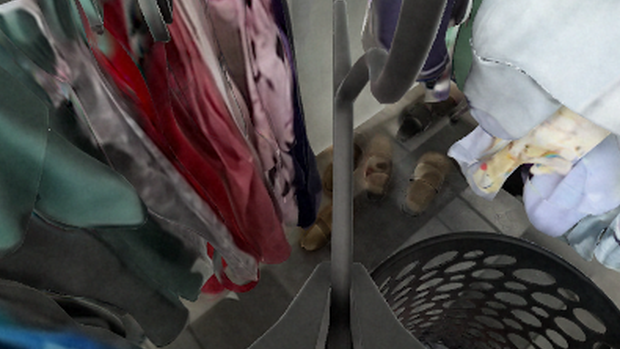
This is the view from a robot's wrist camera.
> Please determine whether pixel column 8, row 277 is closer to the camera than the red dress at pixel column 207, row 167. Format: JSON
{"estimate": true}
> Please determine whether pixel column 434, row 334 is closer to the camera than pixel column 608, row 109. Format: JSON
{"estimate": false}
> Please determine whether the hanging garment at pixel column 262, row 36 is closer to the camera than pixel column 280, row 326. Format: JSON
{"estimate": false}
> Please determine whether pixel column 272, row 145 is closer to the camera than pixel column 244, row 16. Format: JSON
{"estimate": false}
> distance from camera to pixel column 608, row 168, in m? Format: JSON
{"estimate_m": 0.544}
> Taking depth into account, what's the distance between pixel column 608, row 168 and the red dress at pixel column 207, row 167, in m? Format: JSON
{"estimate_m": 0.497}
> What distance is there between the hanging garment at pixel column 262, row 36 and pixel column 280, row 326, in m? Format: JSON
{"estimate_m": 0.432}
